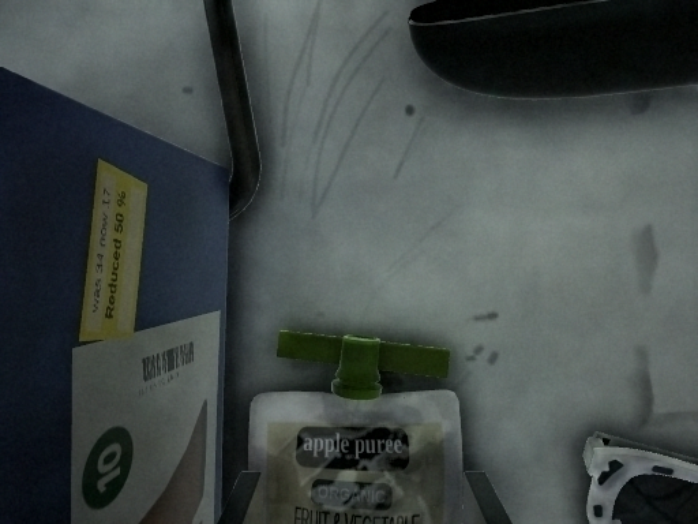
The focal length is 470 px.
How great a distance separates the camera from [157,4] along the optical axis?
21.2 cm

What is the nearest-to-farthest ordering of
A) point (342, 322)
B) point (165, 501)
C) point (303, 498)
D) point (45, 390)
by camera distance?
point (45, 390)
point (165, 501)
point (303, 498)
point (342, 322)

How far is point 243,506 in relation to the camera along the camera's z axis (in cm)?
13.6

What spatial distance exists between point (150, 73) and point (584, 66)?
0.578 feet

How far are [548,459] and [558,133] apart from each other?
0.120 m

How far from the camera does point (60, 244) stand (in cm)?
9.9

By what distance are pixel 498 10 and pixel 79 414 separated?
0.149m

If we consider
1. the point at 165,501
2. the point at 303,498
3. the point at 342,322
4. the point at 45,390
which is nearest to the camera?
the point at 45,390

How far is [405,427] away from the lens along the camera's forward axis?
0.170 metres

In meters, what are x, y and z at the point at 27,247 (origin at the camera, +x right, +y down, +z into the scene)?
(-0.063, -0.003, 0.091)

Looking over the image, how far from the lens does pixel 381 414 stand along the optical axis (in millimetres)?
171

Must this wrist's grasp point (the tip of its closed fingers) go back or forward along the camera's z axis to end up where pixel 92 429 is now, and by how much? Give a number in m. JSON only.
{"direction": "back", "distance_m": 0.056}

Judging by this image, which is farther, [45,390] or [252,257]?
[252,257]

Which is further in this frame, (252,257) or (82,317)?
(252,257)

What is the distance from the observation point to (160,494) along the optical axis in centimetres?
13.9

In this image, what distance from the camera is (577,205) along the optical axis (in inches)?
6.84

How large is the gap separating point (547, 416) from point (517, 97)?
113 millimetres

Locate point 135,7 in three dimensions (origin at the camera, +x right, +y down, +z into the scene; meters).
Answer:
(-0.098, -0.116, 0.214)

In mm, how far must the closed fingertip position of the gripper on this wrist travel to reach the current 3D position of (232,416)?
61

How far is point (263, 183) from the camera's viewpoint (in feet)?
0.644

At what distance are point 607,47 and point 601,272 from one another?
0.078 meters

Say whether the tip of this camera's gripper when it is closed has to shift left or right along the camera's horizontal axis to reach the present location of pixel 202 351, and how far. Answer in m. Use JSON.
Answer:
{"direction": "left", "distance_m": 0.056}

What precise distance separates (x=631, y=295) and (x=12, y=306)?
18.3cm

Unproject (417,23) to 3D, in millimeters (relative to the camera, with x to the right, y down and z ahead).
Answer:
(22, -75, 147)

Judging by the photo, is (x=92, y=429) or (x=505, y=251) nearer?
(x=92, y=429)

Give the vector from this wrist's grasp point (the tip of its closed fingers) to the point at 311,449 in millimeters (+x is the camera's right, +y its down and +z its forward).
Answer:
(-18, -12, 5)

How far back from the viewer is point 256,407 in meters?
0.175
